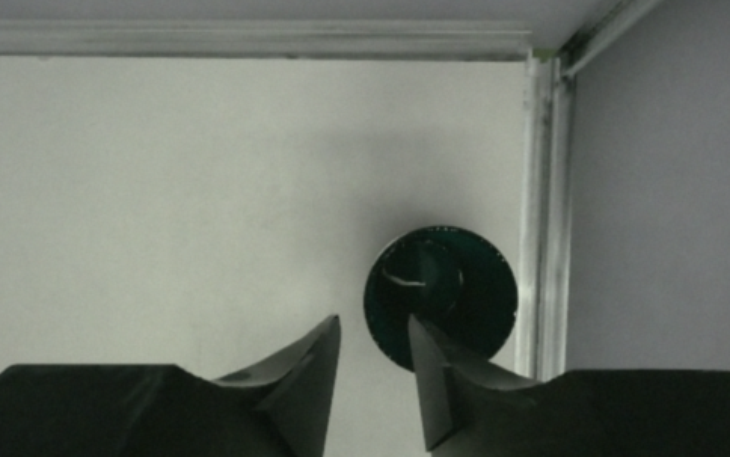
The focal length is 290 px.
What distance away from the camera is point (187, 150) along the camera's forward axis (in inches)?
10.26

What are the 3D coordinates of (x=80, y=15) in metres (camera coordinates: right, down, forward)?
(-0.261, -0.192, 0.301)

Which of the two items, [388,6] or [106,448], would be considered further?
[388,6]

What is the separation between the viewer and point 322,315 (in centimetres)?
25.0

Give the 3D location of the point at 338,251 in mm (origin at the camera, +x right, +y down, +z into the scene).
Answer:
(-22, 22, 251)

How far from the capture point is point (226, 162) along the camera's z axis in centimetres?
25.9

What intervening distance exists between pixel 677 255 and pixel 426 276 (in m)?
0.17

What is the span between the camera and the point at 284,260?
0.830ft

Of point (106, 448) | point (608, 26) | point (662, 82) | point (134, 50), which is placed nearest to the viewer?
point (106, 448)

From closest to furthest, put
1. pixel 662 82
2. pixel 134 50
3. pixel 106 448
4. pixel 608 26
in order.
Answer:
pixel 106 448
pixel 662 82
pixel 608 26
pixel 134 50

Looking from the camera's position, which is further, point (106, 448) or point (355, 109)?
point (355, 109)

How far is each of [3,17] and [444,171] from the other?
433 millimetres

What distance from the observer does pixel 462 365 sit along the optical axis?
75 mm

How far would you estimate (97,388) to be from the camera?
0.106 ft

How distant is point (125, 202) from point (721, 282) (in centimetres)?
42.9

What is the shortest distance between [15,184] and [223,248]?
183mm

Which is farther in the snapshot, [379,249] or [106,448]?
[379,249]

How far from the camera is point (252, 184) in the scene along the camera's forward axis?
0.843 feet

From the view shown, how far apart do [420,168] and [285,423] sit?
0.22 metres

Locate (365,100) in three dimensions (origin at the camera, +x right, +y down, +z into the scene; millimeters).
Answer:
(2, -105, 255)

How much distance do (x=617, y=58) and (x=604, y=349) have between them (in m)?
0.25

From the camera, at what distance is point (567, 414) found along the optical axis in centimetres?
3.1

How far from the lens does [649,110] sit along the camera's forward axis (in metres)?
0.22
